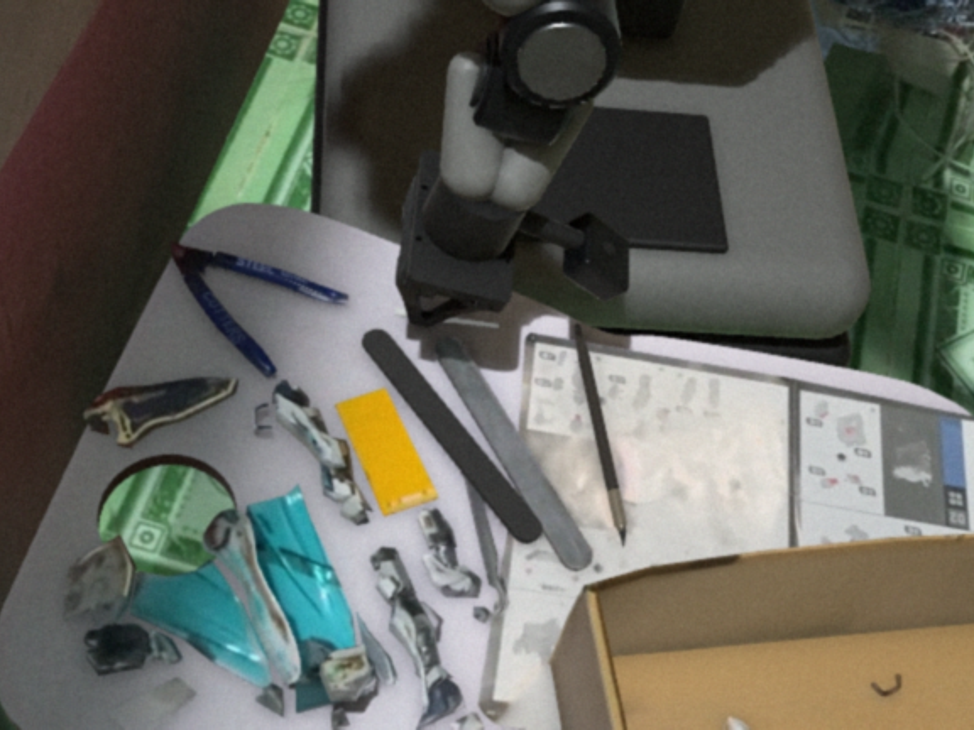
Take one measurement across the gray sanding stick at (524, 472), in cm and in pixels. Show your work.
Real span ≈ 18.4 cm
Edges: (442, 338), (584, 569)
Span in the image = √((584 − 442)² + (569 − 338)²) = 271 px
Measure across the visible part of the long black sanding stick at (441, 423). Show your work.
Real span ≈ 18.2 cm
Edges: (368, 331), (535, 540)
Span in the image = √((535 − 368)² + (540 − 331)²) = 268 px
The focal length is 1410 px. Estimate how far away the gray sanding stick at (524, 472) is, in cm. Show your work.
Depth = focal length × real span ÷ span in the image = 1410 × 18.4 ÷ 271 = 95.7 cm
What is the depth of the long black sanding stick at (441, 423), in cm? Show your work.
Depth = focal length × real span ÷ span in the image = 1410 × 18.2 ÷ 268 = 95.8 cm
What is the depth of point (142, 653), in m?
0.795
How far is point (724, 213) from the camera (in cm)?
119.7
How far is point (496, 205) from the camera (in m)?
0.825
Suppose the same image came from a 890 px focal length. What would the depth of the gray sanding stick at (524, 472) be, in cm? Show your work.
Depth = focal length × real span ÷ span in the image = 890 × 18.4 ÷ 271 = 60.4 cm
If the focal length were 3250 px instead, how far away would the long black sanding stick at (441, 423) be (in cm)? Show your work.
Depth = focal length × real span ÷ span in the image = 3250 × 18.2 ÷ 268 = 220.7 cm
